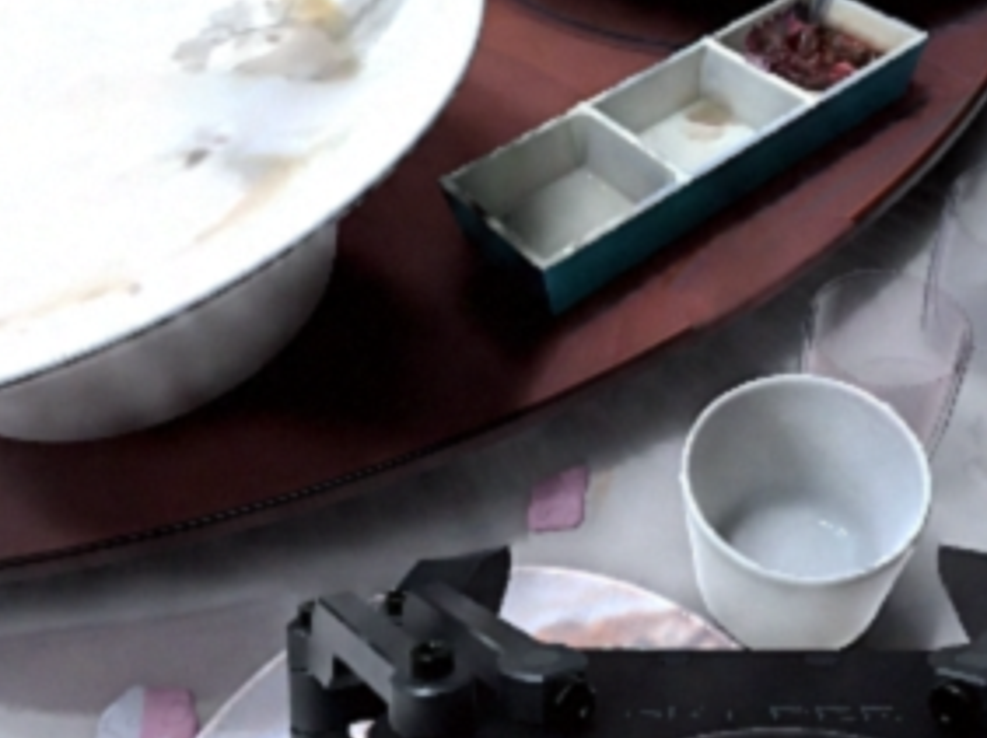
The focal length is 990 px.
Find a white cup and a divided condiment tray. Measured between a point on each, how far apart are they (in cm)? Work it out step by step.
White cup: at (806, 554), depth: about 34.0 cm
Divided condiment tray: at (708, 106), depth: about 43.9 cm
Difference across the image: about 17.8 cm
Depth difference = 43.9 - 34.0 = 9.9 cm
Distance = sqrt(difference across the image^2 + depth difference^2) = sqrt(17.8^2 + 9.9^2) = 20.4 cm
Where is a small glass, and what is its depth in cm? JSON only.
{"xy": [981, 246], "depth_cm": 35.0}
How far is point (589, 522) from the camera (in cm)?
36.1
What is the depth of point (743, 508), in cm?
35.0
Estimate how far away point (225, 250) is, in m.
0.271
